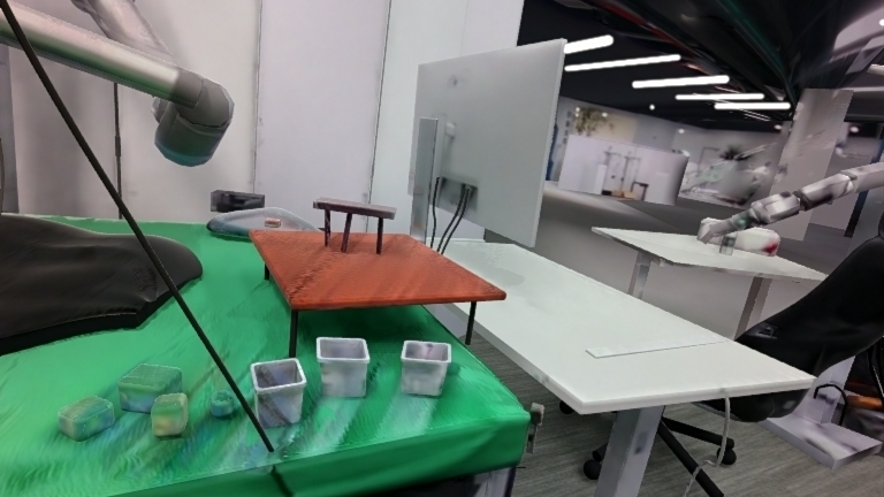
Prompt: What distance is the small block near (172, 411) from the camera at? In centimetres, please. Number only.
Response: 37.3

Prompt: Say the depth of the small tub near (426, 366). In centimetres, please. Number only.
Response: 48.1

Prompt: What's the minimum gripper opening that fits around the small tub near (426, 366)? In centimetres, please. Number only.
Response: 4.8

